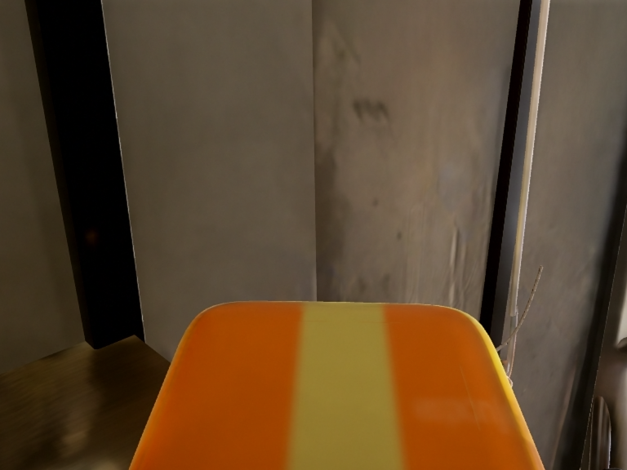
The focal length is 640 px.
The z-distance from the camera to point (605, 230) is 34.3 in.
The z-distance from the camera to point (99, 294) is 13.5 in.
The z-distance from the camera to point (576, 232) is 31.8 in.
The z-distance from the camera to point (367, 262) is 21.0 in.
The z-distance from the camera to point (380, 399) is 5.6 in.
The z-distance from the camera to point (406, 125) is 20.1 in.
